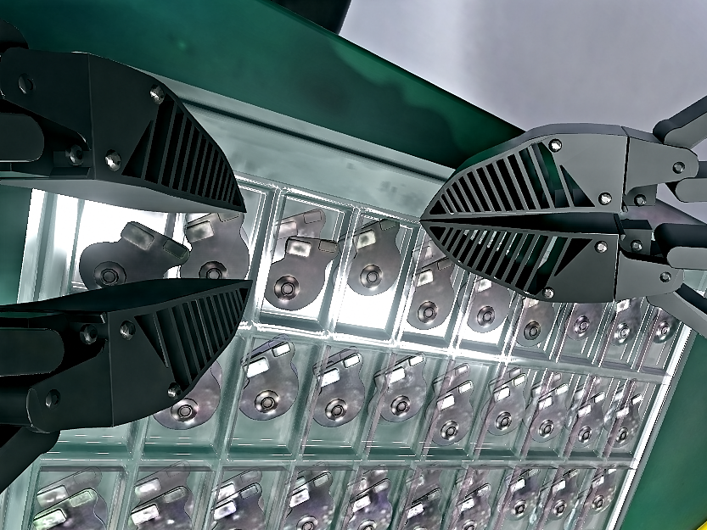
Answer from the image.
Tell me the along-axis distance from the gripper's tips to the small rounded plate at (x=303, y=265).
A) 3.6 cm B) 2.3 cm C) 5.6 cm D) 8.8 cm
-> A)
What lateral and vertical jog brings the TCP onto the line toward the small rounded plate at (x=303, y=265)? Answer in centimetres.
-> 1.5 cm right, then 0.6 cm down.
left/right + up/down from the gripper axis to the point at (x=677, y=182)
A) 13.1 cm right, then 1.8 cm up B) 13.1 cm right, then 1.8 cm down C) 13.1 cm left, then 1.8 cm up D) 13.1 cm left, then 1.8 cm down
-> A)
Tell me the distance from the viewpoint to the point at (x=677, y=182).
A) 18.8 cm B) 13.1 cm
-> A)
